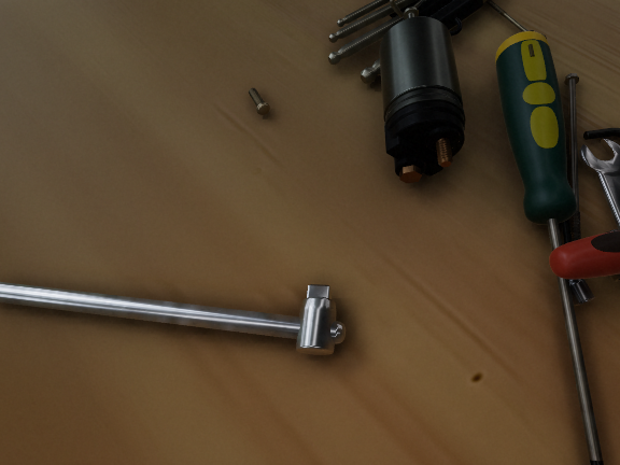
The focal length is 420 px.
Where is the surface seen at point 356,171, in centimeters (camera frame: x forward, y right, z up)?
(25.1, 2.9, 3.7)

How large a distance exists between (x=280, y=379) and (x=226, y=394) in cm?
2.7

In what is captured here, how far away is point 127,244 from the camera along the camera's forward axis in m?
0.25

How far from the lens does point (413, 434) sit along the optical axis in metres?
0.19

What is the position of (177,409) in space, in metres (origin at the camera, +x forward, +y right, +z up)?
(0.205, -0.063, -0.085)

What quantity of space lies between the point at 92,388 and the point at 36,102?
0.21 meters

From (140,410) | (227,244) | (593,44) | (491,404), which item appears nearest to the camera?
(491,404)

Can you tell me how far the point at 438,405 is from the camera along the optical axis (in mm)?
190

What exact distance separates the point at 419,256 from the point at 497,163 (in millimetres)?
78

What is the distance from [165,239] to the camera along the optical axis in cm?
24.7

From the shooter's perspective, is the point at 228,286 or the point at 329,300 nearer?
the point at 329,300

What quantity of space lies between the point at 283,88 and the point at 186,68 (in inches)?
2.98

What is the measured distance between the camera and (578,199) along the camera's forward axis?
0.22 metres

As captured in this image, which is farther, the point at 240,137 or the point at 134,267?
the point at 240,137

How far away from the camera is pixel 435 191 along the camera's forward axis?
0.24m

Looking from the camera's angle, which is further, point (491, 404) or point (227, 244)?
point (227, 244)

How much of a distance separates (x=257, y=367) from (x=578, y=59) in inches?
11.12

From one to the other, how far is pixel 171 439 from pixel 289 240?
11.3cm

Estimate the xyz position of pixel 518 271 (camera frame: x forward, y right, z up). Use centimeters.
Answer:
(21.1, 11.0, -2.1)

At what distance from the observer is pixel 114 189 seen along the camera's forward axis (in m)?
0.27

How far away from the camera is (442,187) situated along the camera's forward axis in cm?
23.9

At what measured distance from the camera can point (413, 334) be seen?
20.5cm

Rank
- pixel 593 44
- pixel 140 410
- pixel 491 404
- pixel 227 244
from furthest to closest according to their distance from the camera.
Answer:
pixel 593 44
pixel 227 244
pixel 140 410
pixel 491 404
